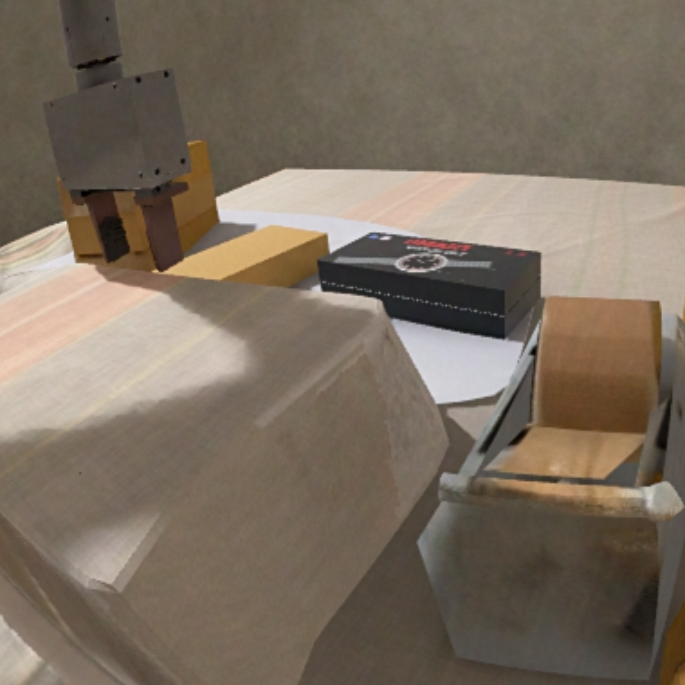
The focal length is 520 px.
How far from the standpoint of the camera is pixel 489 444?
0.195 m

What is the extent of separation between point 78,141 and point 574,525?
0.430 meters

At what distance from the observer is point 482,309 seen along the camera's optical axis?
0.403m

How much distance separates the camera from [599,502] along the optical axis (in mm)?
142

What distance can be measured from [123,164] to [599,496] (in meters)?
0.369

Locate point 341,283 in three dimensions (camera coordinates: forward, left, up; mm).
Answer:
(489, 1, 55)

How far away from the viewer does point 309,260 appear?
581 mm

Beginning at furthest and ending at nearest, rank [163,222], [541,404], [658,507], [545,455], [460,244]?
[460,244] > [163,222] > [541,404] > [545,455] > [658,507]

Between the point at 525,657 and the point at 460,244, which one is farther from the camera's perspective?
the point at 460,244

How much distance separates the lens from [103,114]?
34.0cm

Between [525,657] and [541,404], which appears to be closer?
[525,657]

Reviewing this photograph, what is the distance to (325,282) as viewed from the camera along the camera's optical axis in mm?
501

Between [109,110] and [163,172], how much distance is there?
6.4 centimetres

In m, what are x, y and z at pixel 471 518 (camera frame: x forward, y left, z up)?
(0.169, -0.042, -0.061)

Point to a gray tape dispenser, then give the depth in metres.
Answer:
(507, 541), 0.163 metres

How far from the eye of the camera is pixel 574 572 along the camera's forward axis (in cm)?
15.4

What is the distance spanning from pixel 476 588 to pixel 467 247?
0.357m

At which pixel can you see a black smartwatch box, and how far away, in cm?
(401, 258), 47.1 cm

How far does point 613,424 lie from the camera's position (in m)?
0.199
